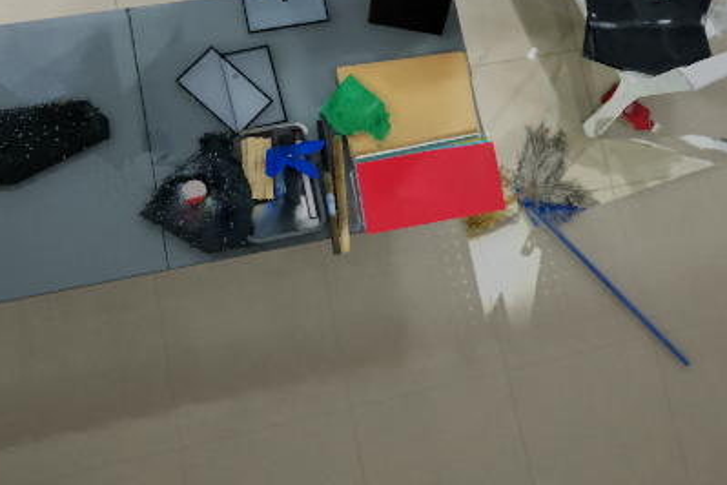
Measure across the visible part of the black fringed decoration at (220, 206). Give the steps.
Real size ≈ 27.8 cm
Edge pixels: (175, 168), (253, 233)
Size in the image = sqrt((253 - 175)^2 + (233 - 168)^2) = 102 px
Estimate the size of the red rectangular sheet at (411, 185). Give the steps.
Real size ≈ 40.6 cm
Edge pixels: (359, 195), (498, 169)
Size in the image = sqrt((498 - 359)^2 + (195 - 169)^2) = 141 px
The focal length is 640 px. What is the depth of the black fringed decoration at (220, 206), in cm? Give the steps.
Distance from the camera = focal length * real size / size in the image = 640 * 27.8 / 102 = 174.4 cm
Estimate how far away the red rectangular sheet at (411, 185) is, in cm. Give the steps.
Distance from the camera = focal length * real size / size in the image = 640 * 40.6 / 141 = 184.3 cm
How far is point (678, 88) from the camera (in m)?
2.182
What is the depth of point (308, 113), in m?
1.824
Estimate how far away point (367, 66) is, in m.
1.843
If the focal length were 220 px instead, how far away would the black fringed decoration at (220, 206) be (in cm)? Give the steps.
Distance from the camera = focal length * real size / size in the image = 220 * 27.8 / 102 = 60.0 cm
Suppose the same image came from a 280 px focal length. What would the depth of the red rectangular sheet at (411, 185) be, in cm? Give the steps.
Distance from the camera = focal length * real size / size in the image = 280 * 40.6 / 141 = 80.6 cm
